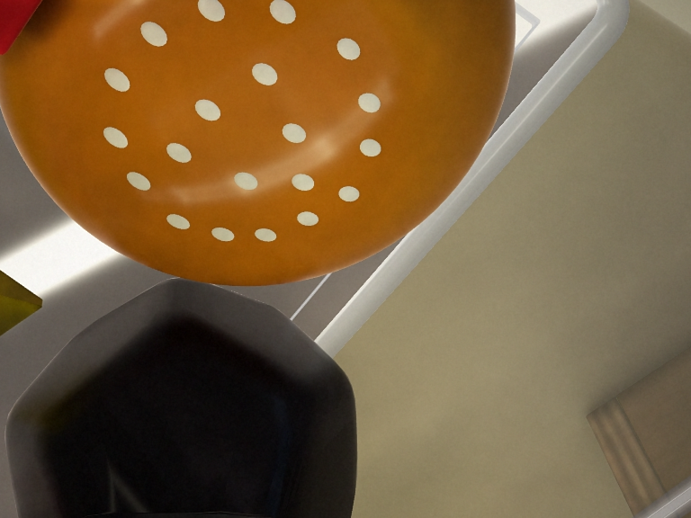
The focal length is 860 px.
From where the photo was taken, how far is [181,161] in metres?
0.106

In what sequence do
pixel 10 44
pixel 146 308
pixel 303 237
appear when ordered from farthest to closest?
pixel 146 308 → pixel 303 237 → pixel 10 44

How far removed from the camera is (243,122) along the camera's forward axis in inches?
4.11

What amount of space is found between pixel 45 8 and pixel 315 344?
0.075 m

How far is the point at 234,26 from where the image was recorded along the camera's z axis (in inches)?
3.87

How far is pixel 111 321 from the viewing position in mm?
147

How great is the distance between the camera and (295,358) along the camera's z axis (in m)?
0.139

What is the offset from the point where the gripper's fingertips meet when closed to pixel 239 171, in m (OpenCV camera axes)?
(-0.011, -0.019, 0.027)

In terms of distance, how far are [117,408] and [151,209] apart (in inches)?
1.28

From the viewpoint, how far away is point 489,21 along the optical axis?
0.112 metres

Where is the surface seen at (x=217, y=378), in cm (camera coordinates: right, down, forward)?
(-1.9, 1.8, 12.7)

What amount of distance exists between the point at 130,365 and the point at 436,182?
53 millimetres

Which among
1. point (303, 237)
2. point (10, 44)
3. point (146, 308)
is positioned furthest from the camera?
point (146, 308)

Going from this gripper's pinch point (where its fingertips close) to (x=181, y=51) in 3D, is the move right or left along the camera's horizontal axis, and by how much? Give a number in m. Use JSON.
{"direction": "left", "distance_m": 0.017}

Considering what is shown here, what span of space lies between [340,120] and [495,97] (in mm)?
25

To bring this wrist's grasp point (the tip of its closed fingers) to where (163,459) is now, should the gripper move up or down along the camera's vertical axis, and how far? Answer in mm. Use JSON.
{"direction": "down", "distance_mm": 22}

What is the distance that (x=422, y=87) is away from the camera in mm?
109

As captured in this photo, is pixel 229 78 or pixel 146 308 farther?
pixel 146 308

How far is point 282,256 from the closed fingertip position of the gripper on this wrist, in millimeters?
42

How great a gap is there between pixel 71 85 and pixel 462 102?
50 mm

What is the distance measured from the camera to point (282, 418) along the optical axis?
5.01 inches

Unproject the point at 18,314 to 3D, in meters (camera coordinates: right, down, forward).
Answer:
(-0.056, 0.010, 0.146)

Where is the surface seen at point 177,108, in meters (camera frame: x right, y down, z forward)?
(-0.020, -0.018, 0.102)

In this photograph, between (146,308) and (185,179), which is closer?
(185,179)

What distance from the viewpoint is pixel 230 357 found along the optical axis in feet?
0.424

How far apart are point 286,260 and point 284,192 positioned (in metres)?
0.014
